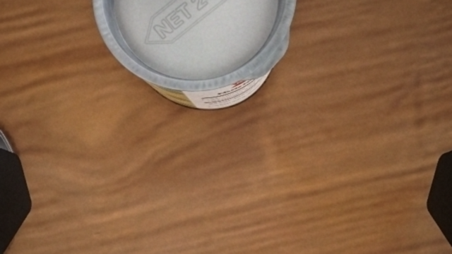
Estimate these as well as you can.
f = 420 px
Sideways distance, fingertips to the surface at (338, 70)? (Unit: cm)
right: 5.0cm
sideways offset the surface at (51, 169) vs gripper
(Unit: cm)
left: 7.9cm
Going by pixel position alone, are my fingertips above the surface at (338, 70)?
no
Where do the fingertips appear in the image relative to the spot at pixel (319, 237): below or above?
above
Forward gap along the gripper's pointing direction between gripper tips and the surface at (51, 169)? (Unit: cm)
9.6cm
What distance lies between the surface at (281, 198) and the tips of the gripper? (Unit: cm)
11.6cm
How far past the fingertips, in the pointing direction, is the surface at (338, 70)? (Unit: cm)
11.8cm
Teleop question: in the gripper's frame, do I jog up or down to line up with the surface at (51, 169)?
down
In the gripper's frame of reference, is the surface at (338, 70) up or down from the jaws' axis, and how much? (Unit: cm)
down: 2.4cm
